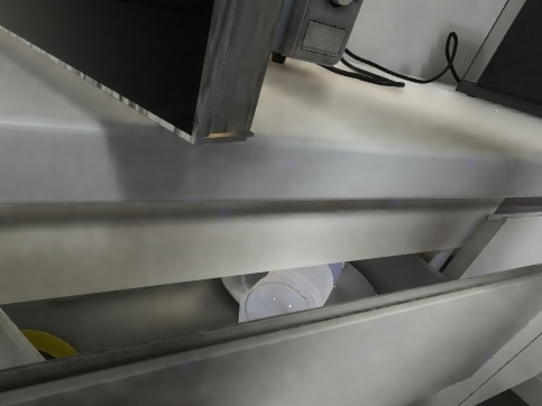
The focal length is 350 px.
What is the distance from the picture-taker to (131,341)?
267mm

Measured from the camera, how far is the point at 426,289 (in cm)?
23.7

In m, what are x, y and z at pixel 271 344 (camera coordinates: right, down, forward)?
(-0.002, 0.063, 0.141)

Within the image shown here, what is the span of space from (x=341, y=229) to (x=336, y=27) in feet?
1.00

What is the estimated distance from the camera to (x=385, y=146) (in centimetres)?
23.4

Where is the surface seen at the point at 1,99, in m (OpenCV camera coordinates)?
(-0.103, -0.037, 0.125)

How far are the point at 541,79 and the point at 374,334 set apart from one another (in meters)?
0.82

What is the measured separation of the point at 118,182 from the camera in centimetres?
14.4

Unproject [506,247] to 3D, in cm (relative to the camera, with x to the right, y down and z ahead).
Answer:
(24.5, 6.3, 43.8)

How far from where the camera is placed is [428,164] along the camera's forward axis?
0.26m

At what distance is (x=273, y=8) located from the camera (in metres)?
0.10

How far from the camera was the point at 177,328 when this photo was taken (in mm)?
299

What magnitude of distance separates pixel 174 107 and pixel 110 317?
257mm

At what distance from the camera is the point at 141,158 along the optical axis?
5.76 inches

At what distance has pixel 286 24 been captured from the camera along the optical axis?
19.22 inches
